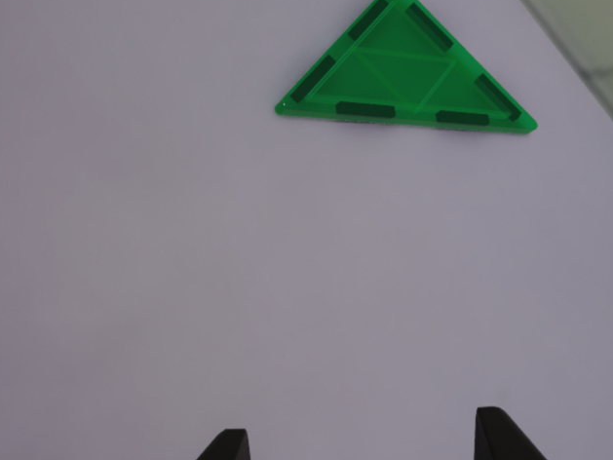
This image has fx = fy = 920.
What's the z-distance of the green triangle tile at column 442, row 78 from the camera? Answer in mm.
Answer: 300
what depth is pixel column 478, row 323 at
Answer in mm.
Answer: 284
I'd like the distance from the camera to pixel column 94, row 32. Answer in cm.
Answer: 25.4
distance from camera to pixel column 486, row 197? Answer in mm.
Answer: 301
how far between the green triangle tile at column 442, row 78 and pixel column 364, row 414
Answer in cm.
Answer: 11.4
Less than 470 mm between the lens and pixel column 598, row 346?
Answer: Yes.
